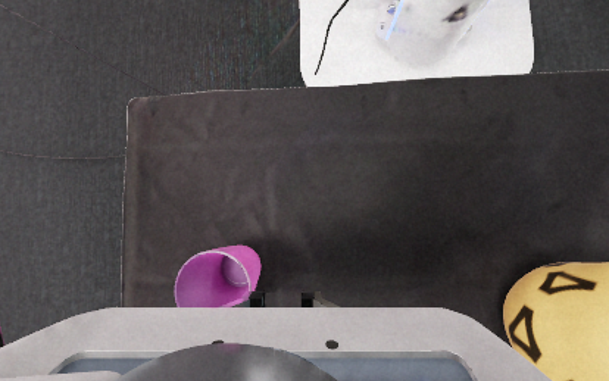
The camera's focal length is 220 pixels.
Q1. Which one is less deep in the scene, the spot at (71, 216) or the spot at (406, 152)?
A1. spot at (406, 152)

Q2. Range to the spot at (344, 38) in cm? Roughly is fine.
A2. 45

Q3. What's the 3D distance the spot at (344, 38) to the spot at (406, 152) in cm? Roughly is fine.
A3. 31

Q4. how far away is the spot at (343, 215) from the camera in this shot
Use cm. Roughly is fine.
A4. 30

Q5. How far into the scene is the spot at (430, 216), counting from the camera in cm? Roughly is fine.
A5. 29

